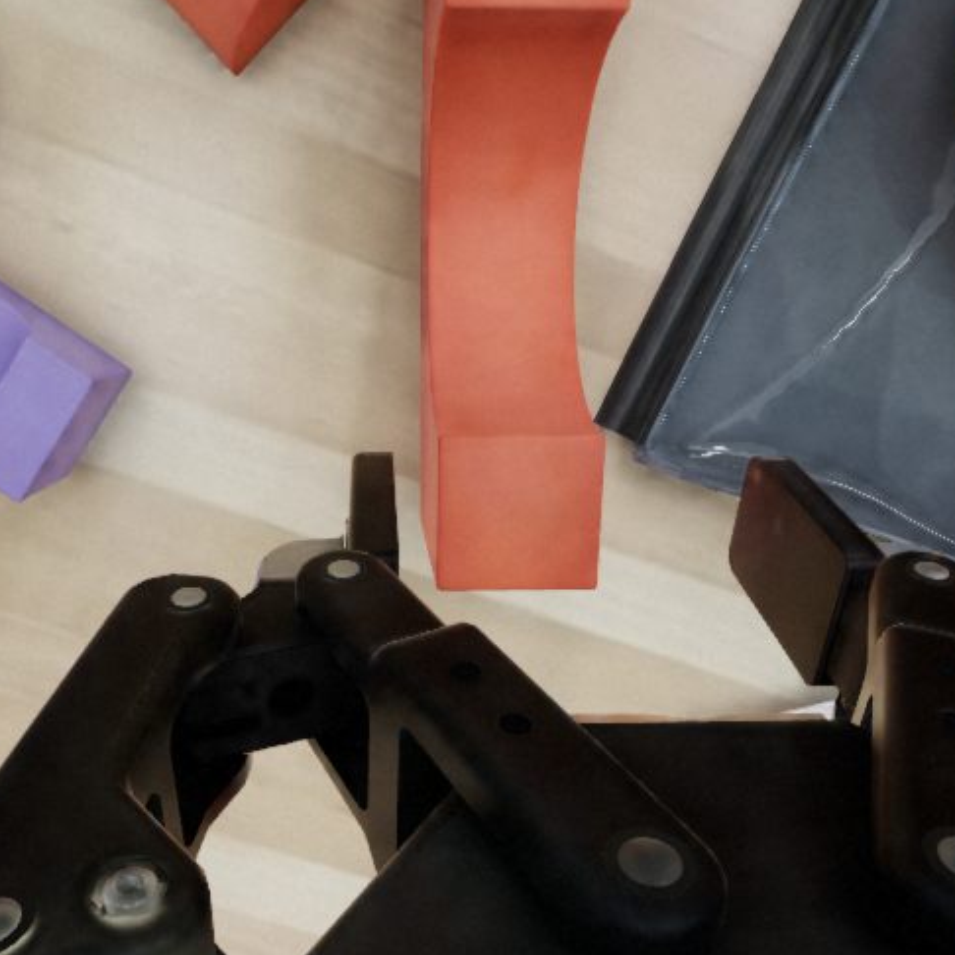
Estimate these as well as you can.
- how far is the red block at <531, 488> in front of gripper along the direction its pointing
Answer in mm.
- about 34 millimeters
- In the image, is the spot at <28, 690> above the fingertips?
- no
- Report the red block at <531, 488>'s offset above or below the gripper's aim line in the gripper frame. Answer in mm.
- down 15 millimeters
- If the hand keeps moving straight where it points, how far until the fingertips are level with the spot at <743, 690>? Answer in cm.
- about 8.7 centimeters
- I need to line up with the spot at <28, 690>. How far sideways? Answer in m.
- left 0.143 meters
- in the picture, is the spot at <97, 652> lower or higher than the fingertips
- lower
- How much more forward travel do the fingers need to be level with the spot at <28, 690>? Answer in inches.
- about 3.5 inches
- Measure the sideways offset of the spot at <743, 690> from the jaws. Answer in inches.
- right 3.2 inches
